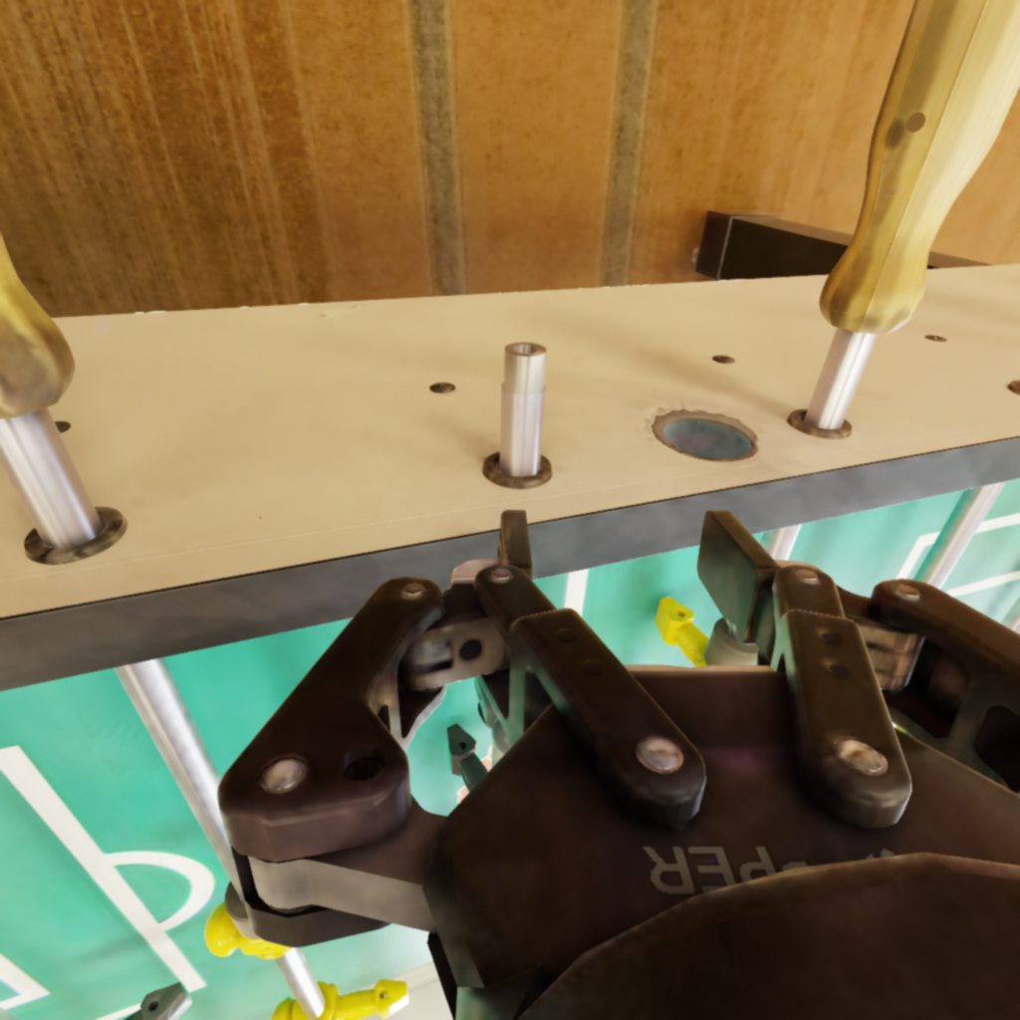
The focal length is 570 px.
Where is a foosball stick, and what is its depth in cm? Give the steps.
Position in the image: (521, 387)
Opposite edges: (521, 475), (524, 342)
Span in pixels = sqrt((524 - 521)^2 + (475 - 342)^2) = 133 px
Physical span ≈ 4.8 cm
Distance = focal length * physical span / span in pixels = 570 * 4.8 / 133 = 20.6 cm
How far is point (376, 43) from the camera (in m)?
0.77
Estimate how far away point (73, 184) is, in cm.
75.4
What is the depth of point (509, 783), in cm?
7.7
